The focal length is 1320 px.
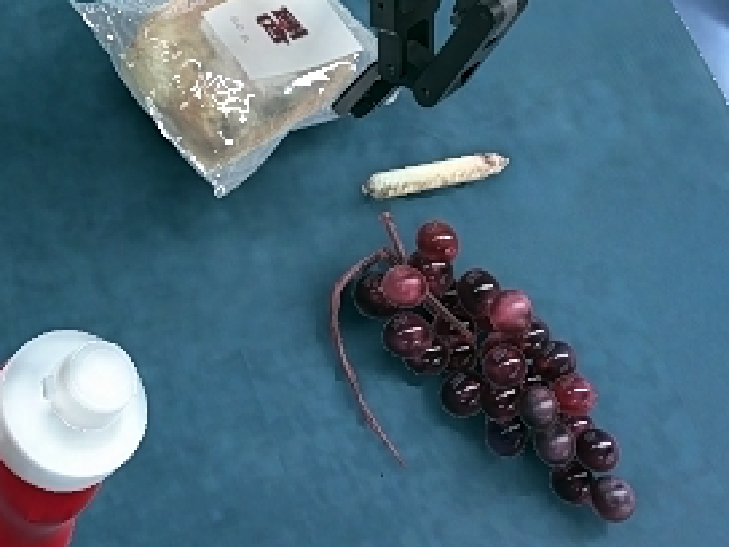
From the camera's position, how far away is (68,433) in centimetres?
34.1

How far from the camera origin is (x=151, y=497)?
52.0 cm

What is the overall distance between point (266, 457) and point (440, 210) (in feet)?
0.575

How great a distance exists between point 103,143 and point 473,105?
8.77 inches

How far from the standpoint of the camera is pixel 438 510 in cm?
58.9

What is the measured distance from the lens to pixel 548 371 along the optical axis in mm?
617

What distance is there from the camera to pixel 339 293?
1.946ft

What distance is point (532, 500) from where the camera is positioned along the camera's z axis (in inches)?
24.34

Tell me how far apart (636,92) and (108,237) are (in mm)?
366

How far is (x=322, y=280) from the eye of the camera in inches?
24.02

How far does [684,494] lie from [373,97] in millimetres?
258

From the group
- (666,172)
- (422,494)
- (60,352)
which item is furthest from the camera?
(666,172)

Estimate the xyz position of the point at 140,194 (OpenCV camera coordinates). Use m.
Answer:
(-0.099, -0.035, 0.578)

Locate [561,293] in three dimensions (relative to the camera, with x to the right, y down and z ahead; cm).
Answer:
(10.0, 1.0, 68.6)

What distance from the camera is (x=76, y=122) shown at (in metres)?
0.576

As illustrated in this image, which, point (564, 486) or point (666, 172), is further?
point (666, 172)
